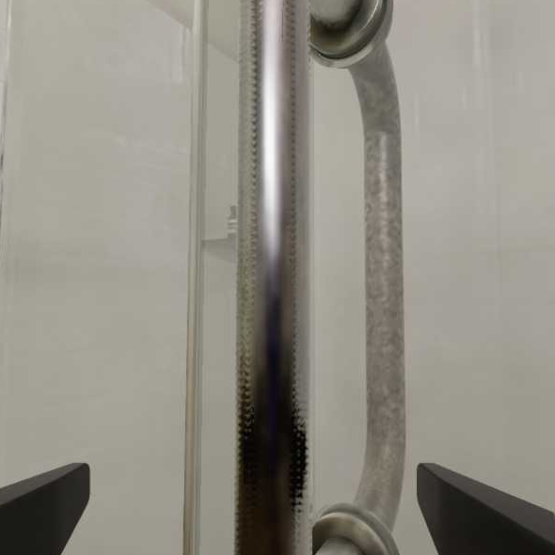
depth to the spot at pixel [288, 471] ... 8.3 centimetres.
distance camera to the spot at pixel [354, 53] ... 14.9 centimetres.
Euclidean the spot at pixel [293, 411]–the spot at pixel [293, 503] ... 2.0 centimetres.
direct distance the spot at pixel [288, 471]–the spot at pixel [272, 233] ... 5.3 centimetres.
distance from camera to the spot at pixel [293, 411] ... 8.4 centimetres.
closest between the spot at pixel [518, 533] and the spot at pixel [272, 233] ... The spot at pixel [518, 533].
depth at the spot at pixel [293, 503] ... 8.3 centimetres.
